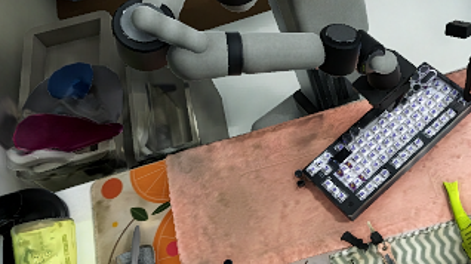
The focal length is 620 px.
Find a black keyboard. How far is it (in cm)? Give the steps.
Pixel: (345, 184)
Edges: (326, 197), (452, 80)
Size in pixels = √((452 - 326)² + (197 - 80)²) = 172 px
True size ≈ 33.8 cm
Distance from the camera = focal length · true size / size in pixels = 620 · 33.8 / 172 = 121.8 cm
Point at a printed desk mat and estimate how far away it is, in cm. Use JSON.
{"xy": [116, 205], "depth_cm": 124.3}
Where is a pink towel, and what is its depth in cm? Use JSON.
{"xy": [208, 184], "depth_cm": 122.5}
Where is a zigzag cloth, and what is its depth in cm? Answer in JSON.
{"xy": [409, 254], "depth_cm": 109.4}
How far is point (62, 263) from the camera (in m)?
1.162
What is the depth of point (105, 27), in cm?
175.7
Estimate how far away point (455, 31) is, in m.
1.122
